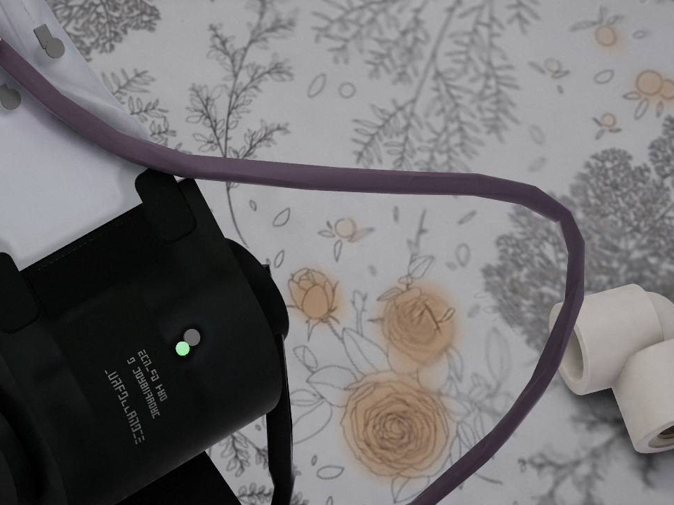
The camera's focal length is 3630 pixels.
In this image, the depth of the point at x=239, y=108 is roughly 1.3 m.
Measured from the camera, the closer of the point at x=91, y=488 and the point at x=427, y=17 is the point at x=91, y=488.
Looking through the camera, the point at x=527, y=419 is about 1.3 m away.
